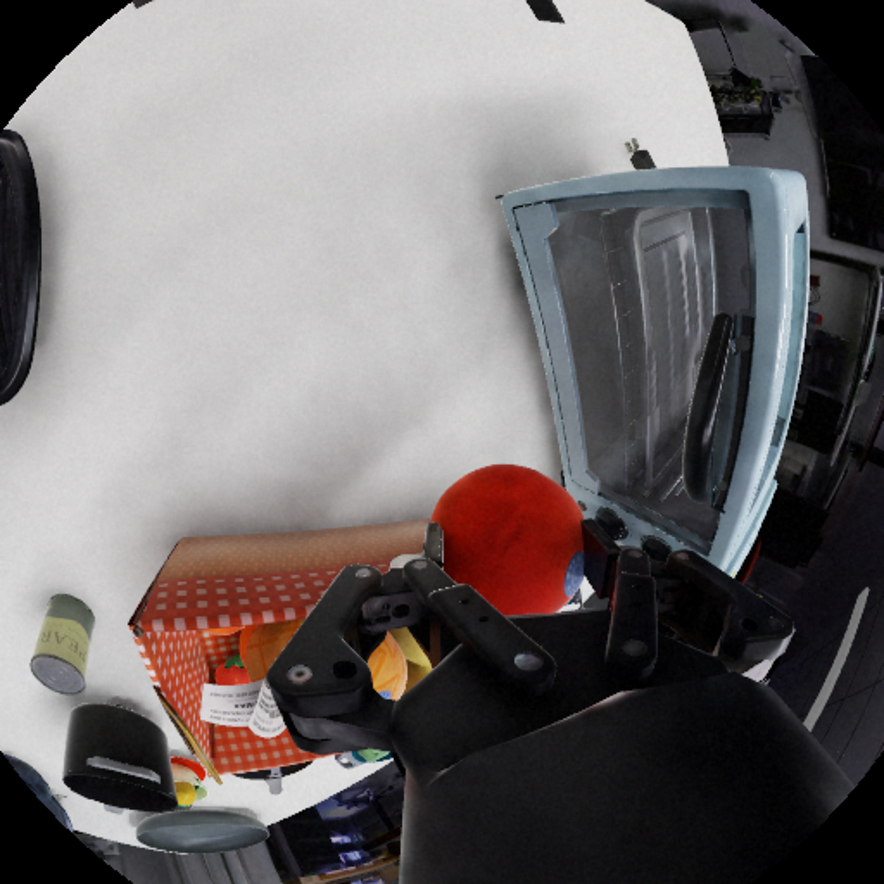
Measured in the wrist cam image, the light blue oven seen at 679,315's vertical distance from the end effector's aim line is 0.111 m up.
The TCP must translate sideways to align with the light blue oven seen at 679,315, by 0.094 m to the right.
Looking down the gripper's axis, the fingertips are behind the light blue oven seen at 679,315 by 0.013 m.
